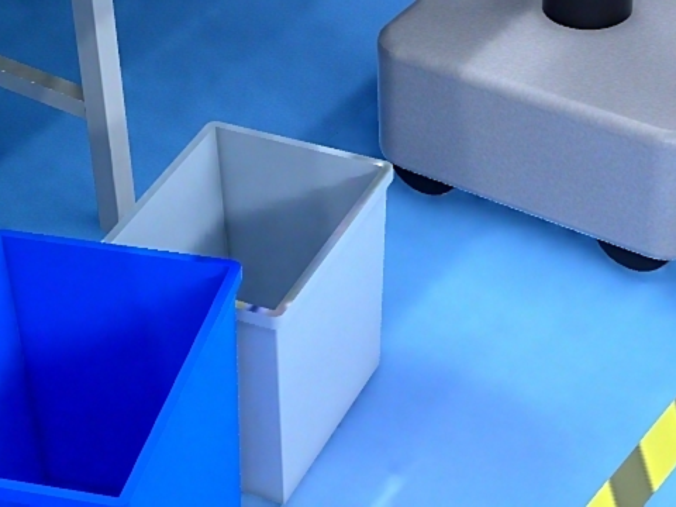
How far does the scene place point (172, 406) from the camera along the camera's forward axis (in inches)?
82.57

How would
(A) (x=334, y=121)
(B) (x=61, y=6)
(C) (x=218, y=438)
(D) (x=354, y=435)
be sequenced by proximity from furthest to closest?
1. (B) (x=61, y=6)
2. (A) (x=334, y=121)
3. (D) (x=354, y=435)
4. (C) (x=218, y=438)

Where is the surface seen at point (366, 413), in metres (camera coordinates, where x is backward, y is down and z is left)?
(-2.641, 0.207, -0.037)

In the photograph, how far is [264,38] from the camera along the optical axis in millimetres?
3382

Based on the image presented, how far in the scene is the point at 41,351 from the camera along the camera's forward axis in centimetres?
242.9

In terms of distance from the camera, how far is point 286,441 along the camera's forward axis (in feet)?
8.06

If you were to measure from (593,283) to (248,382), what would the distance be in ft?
2.12

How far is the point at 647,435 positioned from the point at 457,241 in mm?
473

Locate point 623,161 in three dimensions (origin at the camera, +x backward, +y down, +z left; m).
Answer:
(-2.708, -0.122, -0.378)

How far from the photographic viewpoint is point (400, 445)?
2.59 meters

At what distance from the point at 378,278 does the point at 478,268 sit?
299 millimetres

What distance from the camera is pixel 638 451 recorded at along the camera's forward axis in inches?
101.08

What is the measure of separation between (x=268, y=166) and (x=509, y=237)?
0.47m

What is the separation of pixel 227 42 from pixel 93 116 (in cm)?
57.9

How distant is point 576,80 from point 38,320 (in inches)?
32.54

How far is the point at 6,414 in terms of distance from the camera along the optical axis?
2.41 meters

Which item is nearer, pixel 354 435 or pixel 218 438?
pixel 218 438

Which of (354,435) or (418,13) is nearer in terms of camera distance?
(354,435)

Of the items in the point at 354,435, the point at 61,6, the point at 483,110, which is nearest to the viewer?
the point at 354,435

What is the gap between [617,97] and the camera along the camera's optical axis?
272.5 cm

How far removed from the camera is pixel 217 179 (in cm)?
265.1

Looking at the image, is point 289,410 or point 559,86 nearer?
point 289,410

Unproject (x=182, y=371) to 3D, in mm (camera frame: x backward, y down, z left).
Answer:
(-2141, 123, 163)
